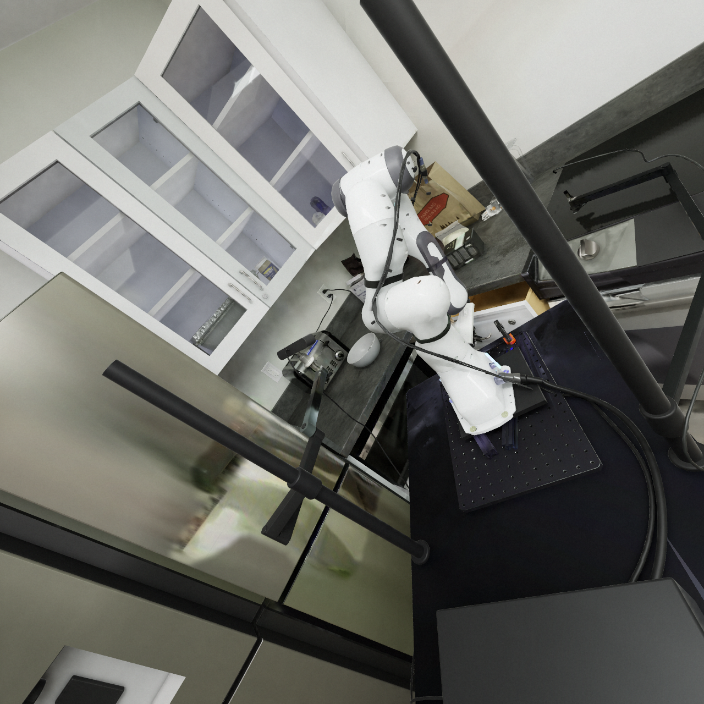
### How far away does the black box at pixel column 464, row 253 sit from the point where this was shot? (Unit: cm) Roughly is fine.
130 cm

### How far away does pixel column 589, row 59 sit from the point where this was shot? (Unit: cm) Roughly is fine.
104 cm

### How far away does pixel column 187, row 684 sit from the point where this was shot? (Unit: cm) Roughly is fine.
76 cm

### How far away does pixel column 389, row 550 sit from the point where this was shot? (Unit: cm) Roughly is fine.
109 cm

